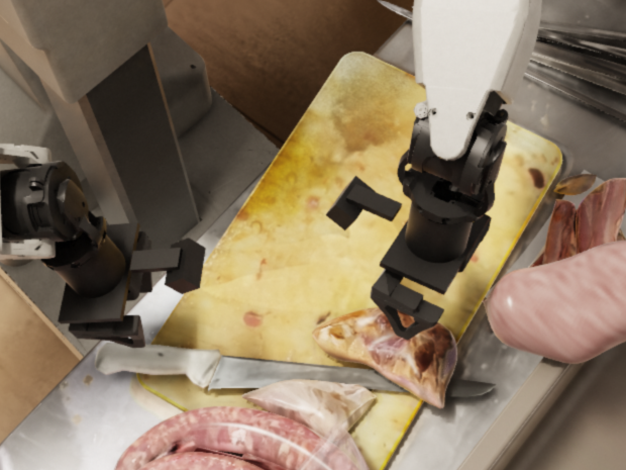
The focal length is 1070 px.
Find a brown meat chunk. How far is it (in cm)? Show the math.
Position in the image: (371, 345)
Endpoints: (338, 317), (453, 372)
Span in the image = sqrt((453 - 338)**2 + (372 - 317)**2) = 127 px
Actual span ~ 13.5 cm
Distance = focal length * actual span / span in the image = 1070 * 13.5 / 127 = 113.7 cm
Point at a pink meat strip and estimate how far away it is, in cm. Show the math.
Position in the image: (609, 210)
Endpoints: (576, 212), (622, 218)
Span in the image = sqrt((622 - 576)**2 + (218 - 212)**2) = 46 px
Actual span ~ 4.9 cm
Distance = focal length * actual span / span in the image = 1070 * 4.9 / 46 = 114.0 cm
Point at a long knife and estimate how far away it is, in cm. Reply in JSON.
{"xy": [198, 363], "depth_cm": 115.9}
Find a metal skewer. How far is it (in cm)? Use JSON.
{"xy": [567, 40], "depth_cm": 127.9}
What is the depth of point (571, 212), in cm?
119.4
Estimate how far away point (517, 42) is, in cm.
82.5
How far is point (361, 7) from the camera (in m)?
2.267
